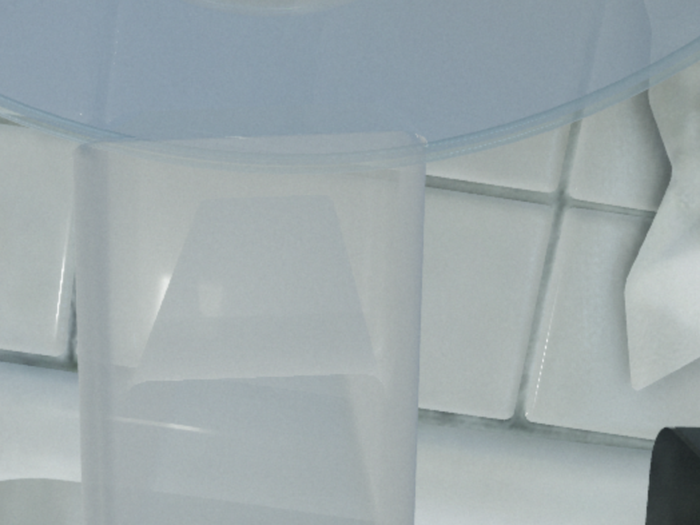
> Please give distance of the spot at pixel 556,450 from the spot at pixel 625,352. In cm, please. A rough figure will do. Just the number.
3
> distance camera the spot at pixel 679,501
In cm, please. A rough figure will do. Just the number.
8
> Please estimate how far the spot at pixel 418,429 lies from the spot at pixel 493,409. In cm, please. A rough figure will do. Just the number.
2
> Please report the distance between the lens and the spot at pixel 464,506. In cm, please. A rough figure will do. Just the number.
32
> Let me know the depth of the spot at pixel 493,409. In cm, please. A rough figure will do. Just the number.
32
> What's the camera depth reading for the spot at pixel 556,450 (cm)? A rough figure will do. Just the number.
32
